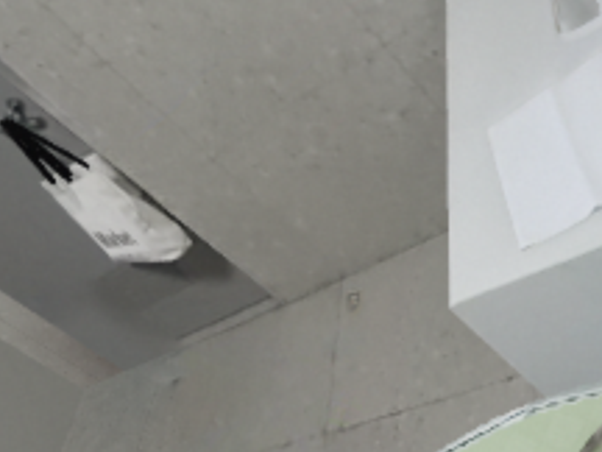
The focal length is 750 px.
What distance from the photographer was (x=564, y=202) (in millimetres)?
731

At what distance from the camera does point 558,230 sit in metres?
0.713

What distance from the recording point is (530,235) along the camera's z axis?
0.734 meters

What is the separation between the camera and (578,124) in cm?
78.7

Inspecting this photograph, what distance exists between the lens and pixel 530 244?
0.727 meters

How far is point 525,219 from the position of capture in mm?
754
